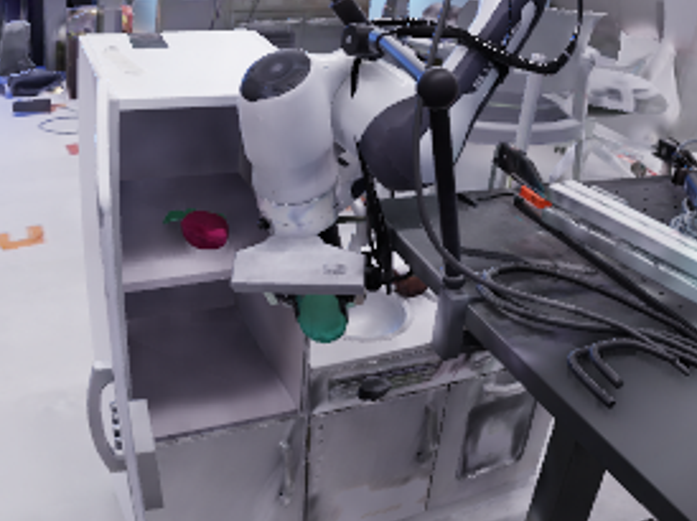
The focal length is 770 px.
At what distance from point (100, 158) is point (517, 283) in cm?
36.2

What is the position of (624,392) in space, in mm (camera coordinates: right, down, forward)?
(198, 98, 531)

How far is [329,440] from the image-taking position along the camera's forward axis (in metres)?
1.126

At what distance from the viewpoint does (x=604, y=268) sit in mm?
687

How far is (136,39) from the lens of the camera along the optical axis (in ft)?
3.276

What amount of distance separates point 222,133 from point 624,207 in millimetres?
647

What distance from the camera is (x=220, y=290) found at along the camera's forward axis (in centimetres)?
127.5

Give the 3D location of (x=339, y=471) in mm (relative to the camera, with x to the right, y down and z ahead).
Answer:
(-20, 324, 1170)

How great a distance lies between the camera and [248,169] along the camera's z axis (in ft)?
3.740

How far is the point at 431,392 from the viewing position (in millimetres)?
1174

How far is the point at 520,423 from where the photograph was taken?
52.55 inches

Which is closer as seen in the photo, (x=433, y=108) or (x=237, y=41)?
(x=433, y=108)

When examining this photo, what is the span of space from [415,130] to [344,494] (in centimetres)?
83.5

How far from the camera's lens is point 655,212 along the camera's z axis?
809mm

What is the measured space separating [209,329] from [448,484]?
49.2cm
